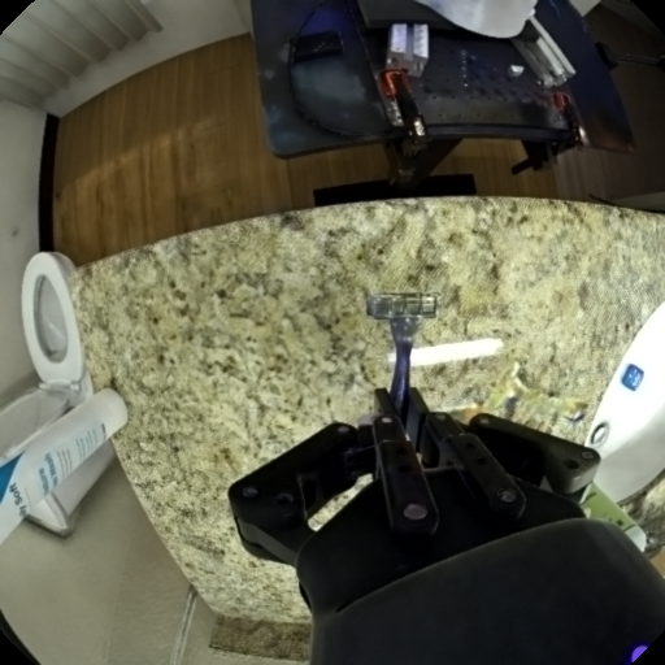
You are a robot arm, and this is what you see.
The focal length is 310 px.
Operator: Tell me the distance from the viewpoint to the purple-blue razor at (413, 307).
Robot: 15.2 cm
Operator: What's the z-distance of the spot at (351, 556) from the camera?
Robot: 5.8 cm
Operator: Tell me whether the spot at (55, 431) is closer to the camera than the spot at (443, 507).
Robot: No
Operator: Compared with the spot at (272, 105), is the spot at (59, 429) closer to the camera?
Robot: Yes
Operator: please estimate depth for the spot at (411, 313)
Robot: 14.9 cm
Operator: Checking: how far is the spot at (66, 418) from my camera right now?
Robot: 17.7 cm
